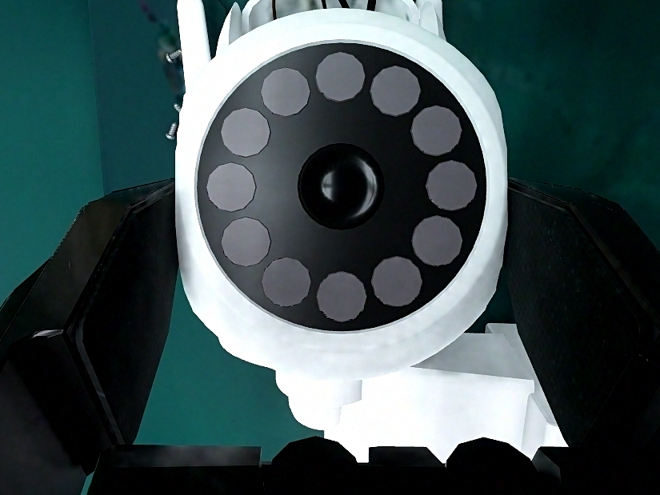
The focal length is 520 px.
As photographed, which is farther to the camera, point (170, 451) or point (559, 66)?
point (559, 66)

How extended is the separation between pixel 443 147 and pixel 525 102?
0.141 metres

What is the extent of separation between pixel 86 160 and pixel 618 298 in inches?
9.27

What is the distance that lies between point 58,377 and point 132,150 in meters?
0.192

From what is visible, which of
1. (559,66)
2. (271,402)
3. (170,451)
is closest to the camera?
(170,451)

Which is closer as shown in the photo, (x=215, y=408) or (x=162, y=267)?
(x=162, y=267)

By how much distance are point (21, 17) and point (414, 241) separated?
8.64 inches

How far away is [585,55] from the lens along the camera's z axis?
0.210m

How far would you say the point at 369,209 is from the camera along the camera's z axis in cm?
9.4

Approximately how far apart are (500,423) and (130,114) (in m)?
0.199

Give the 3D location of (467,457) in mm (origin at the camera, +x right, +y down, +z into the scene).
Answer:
(8, 12, 30)

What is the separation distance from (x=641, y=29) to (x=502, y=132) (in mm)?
152

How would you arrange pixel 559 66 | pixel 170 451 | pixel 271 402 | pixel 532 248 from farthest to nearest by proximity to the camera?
pixel 271 402 → pixel 559 66 → pixel 532 248 → pixel 170 451

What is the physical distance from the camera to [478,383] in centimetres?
19.0

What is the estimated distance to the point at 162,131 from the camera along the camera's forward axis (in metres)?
0.229

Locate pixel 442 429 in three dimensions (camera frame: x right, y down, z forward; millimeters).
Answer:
(42, 68, 196)

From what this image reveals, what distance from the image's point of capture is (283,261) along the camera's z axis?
0.308 ft

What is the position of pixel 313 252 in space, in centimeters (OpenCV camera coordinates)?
(-0.3, 0.1, 9.4)

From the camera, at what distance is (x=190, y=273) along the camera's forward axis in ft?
0.314

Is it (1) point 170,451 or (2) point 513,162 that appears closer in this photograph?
(1) point 170,451

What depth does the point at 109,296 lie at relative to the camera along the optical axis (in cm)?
6.6

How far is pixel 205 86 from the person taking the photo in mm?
96

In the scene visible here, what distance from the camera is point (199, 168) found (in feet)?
0.308
